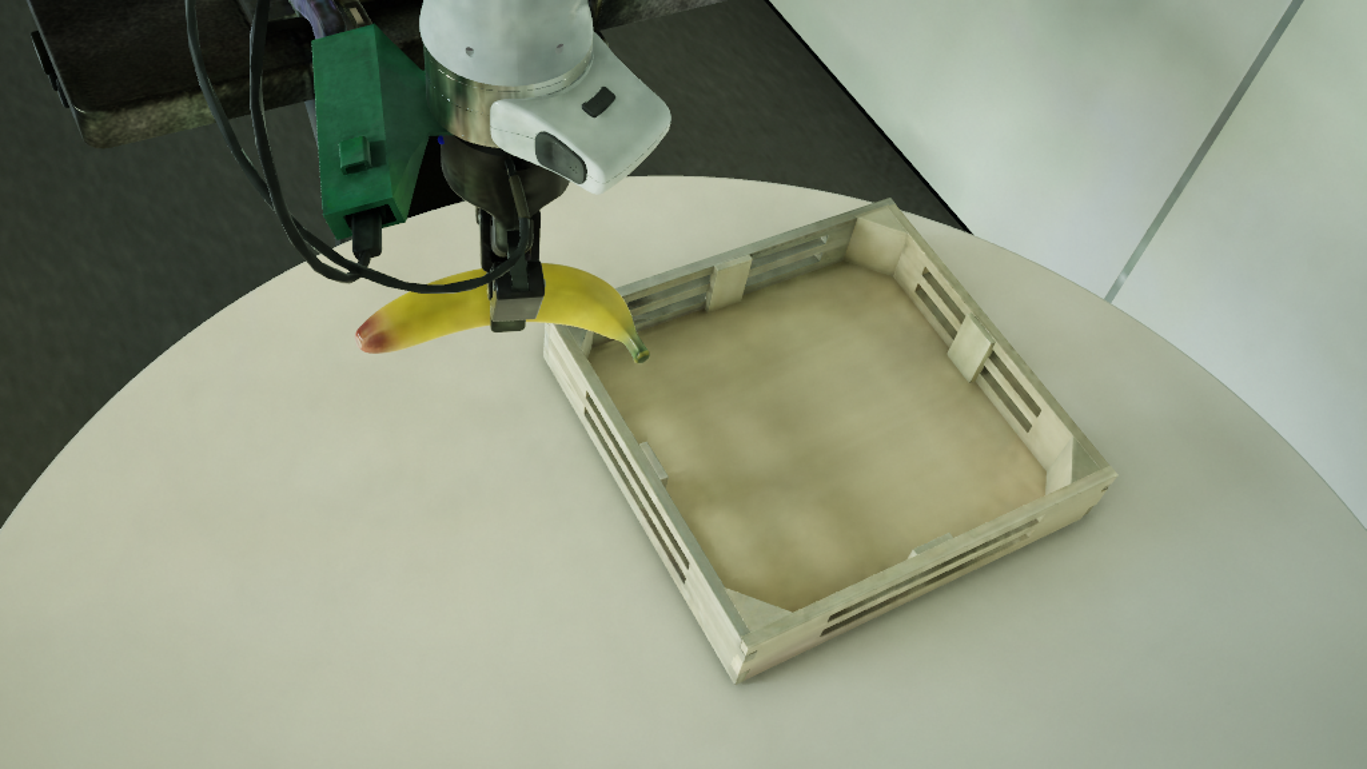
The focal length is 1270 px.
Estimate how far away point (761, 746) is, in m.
0.779
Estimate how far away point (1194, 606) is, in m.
0.881
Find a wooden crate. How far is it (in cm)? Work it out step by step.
Pixel: (820, 478)
Endpoints: (745, 245), (920, 595)
Apparent size = sqrt((920 - 745)^2 + (595 - 245)^2) = 391 px
Actual size ≈ 28.8 cm
Depth = focal length * actual size / apparent size = 1270 * 28.8 / 391 = 93.5 cm
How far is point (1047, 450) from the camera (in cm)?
91.7
